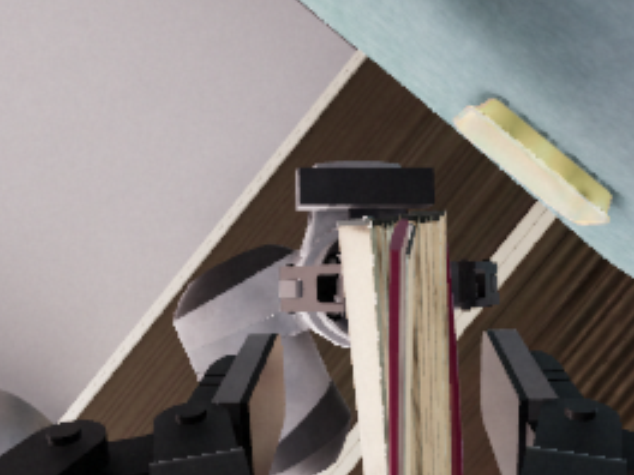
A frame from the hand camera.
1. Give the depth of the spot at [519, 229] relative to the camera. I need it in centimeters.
120.7 cm.
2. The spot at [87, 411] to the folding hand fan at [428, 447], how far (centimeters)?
136.2 cm.
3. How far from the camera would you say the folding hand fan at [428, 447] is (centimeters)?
23.4 cm.
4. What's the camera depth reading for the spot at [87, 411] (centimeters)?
145.9 cm.
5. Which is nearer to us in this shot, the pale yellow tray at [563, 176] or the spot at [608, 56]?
The spot at [608, 56].
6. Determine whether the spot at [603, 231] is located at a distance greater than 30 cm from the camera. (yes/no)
Yes.
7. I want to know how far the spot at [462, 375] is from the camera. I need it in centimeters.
114.7 cm.
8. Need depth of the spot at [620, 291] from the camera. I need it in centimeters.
103.6 cm.
